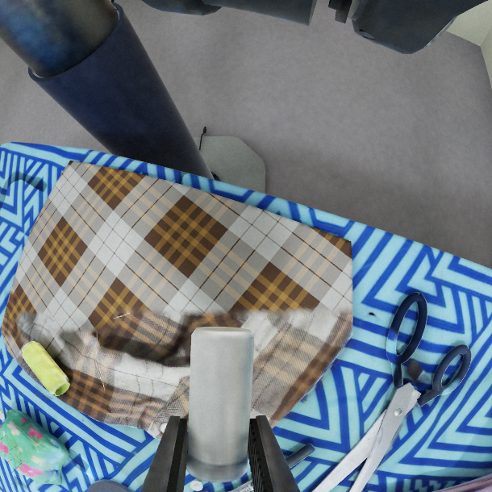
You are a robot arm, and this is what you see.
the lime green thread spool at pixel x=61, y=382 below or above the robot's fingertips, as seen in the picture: above
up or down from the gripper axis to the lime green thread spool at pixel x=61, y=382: down
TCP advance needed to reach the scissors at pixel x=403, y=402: 0.071 m
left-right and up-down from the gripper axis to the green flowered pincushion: 0.182 m left / 0.119 m down
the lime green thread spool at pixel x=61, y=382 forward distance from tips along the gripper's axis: 0.109 m
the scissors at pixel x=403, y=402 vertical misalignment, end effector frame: 0.045 m down
